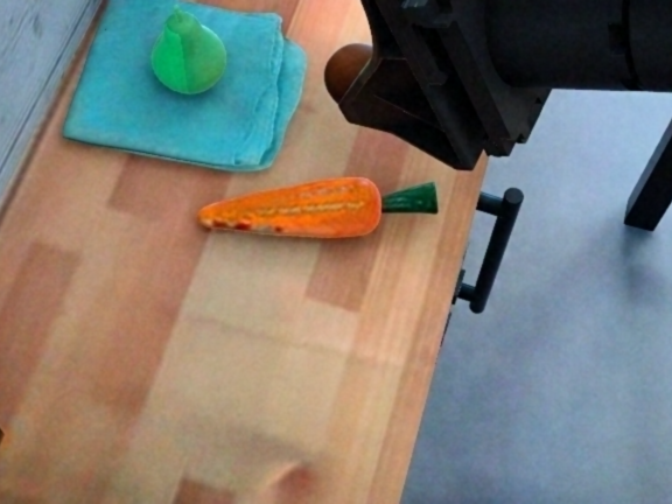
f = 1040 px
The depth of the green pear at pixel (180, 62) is 56.7 centimetres.
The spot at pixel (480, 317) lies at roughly 111.8 centimetres from the camera.
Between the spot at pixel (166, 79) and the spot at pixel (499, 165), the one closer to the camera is the spot at pixel (166, 79).
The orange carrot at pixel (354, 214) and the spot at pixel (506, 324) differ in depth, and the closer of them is the orange carrot at pixel (354, 214).
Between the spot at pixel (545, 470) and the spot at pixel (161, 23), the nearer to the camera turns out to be the spot at pixel (161, 23).
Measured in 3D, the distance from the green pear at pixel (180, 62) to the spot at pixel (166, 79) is 1.5 centimetres.
